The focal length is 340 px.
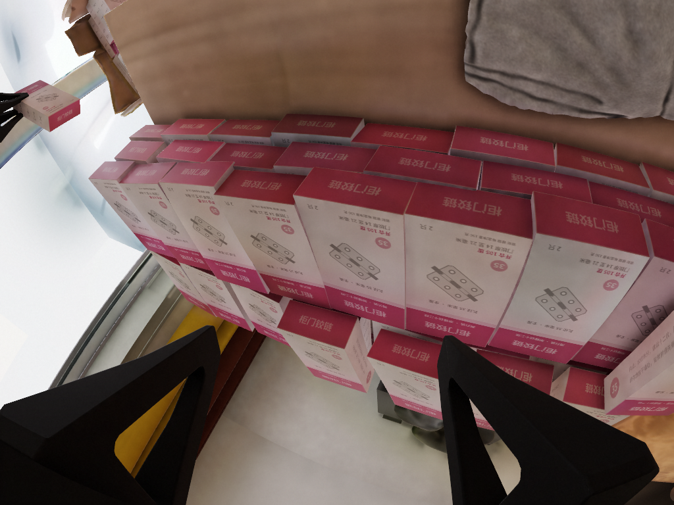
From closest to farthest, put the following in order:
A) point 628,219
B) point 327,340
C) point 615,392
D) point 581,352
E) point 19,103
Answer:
point 628,219 → point 615,392 → point 581,352 → point 327,340 → point 19,103

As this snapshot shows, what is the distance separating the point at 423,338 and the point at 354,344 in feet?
0.193

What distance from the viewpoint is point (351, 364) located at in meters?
0.290

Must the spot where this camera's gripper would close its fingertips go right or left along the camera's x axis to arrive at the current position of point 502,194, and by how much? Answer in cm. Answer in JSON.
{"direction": "right", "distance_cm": 9.1}

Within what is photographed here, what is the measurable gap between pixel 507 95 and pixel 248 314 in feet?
1.147

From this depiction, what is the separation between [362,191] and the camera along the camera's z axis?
0.187m

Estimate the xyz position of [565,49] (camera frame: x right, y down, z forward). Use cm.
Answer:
(12.0, -10.6, 13.0)

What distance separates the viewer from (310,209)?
19.9cm

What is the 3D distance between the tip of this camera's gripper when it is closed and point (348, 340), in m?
0.162

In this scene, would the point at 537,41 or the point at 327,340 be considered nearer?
the point at 537,41

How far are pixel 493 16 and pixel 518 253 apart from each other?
4.89 inches

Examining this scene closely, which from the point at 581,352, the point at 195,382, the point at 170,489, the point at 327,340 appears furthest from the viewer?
the point at 327,340

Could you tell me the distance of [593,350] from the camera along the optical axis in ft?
0.613

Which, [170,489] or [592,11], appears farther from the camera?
[592,11]

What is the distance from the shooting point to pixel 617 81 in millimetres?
124

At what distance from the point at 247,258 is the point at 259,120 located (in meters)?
0.116

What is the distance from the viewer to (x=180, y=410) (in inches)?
3.61

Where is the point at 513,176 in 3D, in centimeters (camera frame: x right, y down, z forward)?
(9.9, -4.3, 17.3)

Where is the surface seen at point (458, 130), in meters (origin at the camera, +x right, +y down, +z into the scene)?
(0.078, -0.079, 0.203)

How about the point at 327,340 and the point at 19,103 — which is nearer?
the point at 327,340

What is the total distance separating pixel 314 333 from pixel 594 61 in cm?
27.5

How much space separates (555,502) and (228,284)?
362 mm

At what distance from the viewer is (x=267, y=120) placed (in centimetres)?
26.7

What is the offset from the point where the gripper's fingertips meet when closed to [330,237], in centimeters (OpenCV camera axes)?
(-0.1, -4.1, 9.9)

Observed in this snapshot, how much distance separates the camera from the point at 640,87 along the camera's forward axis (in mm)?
117

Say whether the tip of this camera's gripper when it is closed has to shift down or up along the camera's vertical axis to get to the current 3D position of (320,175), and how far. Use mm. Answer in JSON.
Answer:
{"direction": "up", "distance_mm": 78}

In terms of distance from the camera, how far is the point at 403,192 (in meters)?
0.181
